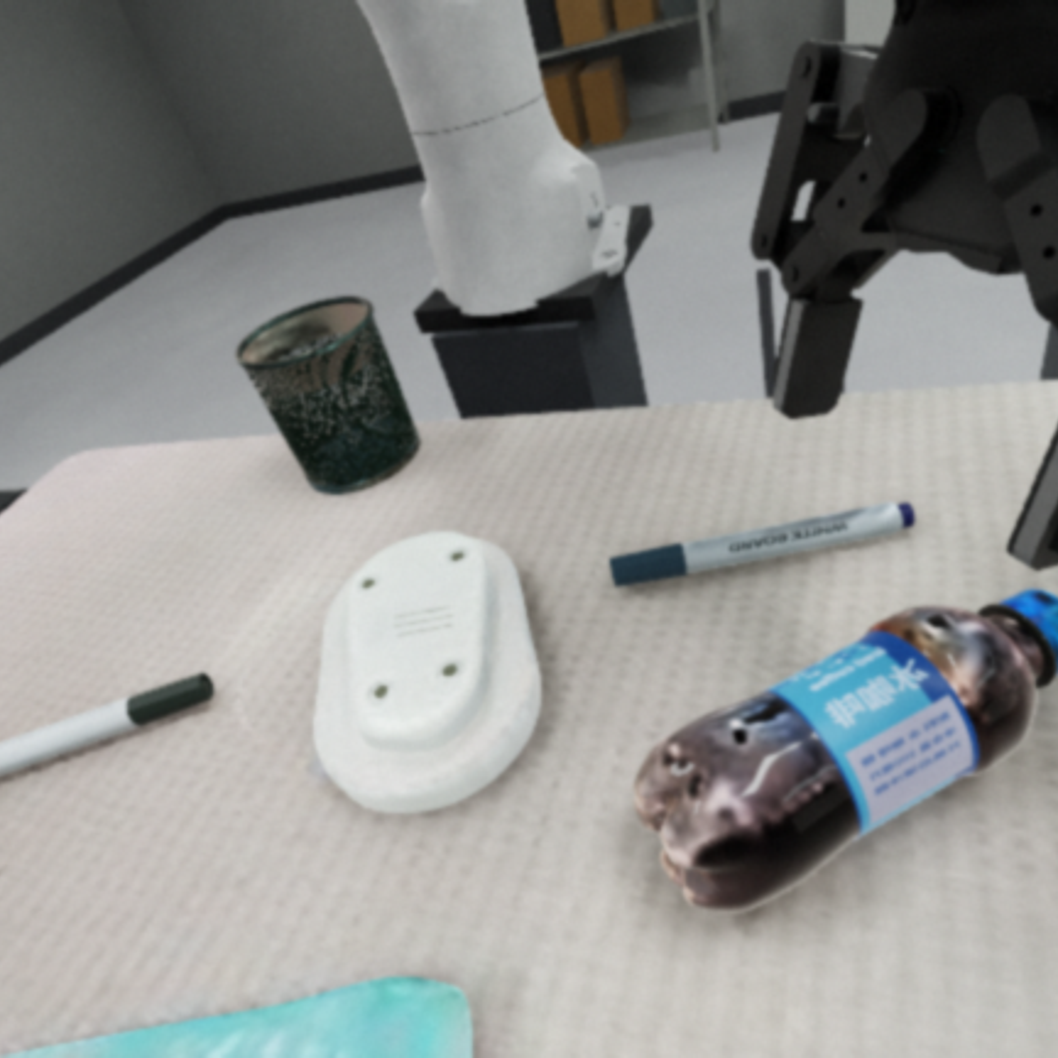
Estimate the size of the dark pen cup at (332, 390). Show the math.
Real size ≈ 13.0 cm
Edges: (292, 308), (379, 483)
Size in pixels = sqrt((379 - 292)^2 + (483 - 308)^2) = 195 px
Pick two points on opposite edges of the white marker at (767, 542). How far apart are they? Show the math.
Real size ≈ 10.5 cm
Edges: (686, 559), (913, 513)
Size in pixels = sqrt((913 - 686)^2 + (559 - 513)^2) = 232 px
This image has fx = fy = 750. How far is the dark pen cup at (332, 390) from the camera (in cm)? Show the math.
Distance = focal length * real size / size in pixels = 750 * 13.0 / 195 = 50.0 cm
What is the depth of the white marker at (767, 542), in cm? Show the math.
Distance = focal length * real size / size in pixels = 750 * 10.5 / 232 = 33.9 cm
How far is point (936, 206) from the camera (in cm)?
17.8
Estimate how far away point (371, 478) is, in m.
0.488
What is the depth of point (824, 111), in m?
0.206
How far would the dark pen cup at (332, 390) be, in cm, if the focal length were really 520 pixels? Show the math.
Distance = focal length * real size / size in pixels = 520 * 13.0 / 195 = 34.7 cm
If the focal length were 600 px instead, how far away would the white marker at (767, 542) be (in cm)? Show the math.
Distance = focal length * real size / size in pixels = 600 * 10.5 / 232 = 27.2 cm
